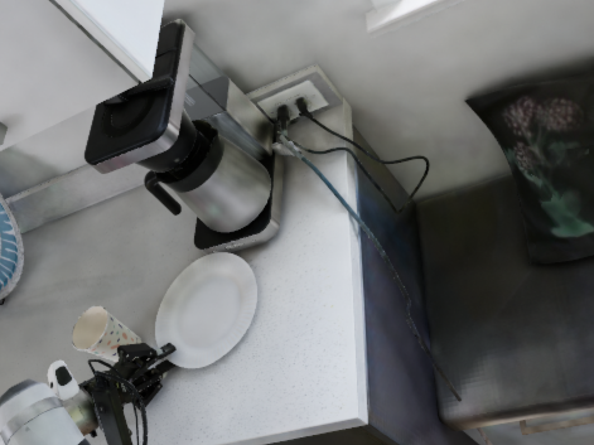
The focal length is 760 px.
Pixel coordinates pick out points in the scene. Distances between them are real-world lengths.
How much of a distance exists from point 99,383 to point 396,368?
527 millimetres

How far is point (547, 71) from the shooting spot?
1436 mm

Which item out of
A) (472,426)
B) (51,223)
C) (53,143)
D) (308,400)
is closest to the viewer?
(308,400)

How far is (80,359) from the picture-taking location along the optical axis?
4.949 ft

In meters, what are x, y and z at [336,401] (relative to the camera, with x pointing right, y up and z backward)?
(0.059, -0.273, -1.154)

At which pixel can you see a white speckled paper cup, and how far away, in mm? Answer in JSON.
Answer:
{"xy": [92, 339], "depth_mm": 1420}

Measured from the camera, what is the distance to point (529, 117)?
138.7cm

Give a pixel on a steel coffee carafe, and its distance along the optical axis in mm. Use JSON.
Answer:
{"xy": [231, 207], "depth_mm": 1343}

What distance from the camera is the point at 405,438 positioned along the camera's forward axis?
131.1cm

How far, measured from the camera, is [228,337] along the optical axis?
1319mm

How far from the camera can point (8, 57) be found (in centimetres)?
90.6

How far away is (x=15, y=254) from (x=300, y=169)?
0.704 m

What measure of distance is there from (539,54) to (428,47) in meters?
0.207

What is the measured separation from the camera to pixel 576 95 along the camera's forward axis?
1355 millimetres

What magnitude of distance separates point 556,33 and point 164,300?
2.859ft

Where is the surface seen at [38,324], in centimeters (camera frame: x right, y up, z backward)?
(-56.4, -22.3, -163.8)

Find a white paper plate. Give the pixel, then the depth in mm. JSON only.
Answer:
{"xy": [228, 298], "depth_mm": 1376}

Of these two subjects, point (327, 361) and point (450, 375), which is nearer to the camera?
point (327, 361)

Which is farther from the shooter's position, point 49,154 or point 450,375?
point 49,154

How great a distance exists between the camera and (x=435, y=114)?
5.030ft
